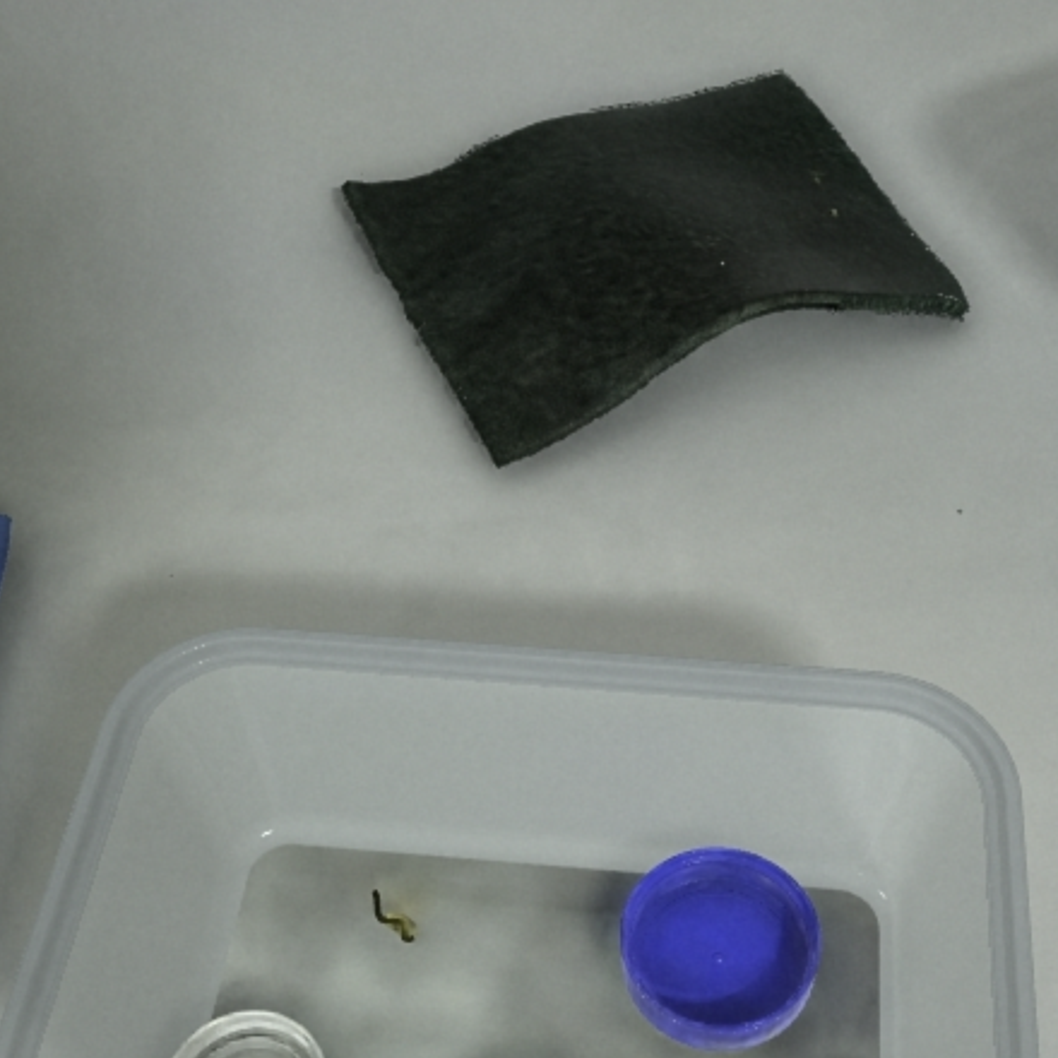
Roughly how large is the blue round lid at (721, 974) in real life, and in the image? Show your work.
Actual span ≈ 4.1 cm
Edges: (721, 847), (721, 1050)
Span in the image = 1050 - 847 = 203 px
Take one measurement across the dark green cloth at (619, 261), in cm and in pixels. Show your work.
Actual span ≈ 14.3 cm
Edges: (413, 327), (874, 181)
Span in the image = sqrt((874 - 413)^2 + (327 - 181)^2) = 484 px
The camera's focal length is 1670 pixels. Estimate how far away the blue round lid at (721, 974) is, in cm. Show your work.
Distance = focal length * actual span / span in the image = 1670 * 4.1 / 203 = 33.7 cm
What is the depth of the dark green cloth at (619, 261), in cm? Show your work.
Distance = focal length * actual span / span in the image = 1670 * 14.3 / 484 = 49.3 cm
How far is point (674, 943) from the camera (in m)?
0.34
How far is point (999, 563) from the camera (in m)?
0.41
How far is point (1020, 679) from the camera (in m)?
0.39
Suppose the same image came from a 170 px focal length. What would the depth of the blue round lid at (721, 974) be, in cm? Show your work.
Distance = focal length * actual span / span in the image = 170 * 4.1 / 203 = 3.4 cm
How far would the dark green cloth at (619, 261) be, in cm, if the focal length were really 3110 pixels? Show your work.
Distance = focal length * actual span / span in the image = 3110 * 14.3 / 484 = 91.9 cm
